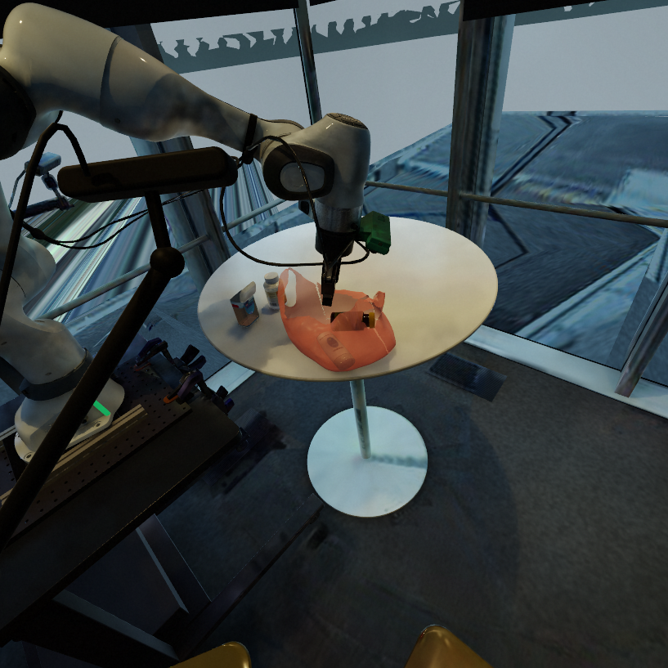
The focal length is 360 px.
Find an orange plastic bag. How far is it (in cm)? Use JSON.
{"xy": [343, 334], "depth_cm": 77.1}
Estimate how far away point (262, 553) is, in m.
1.415
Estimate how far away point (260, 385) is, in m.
2.267
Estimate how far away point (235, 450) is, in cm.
192.4
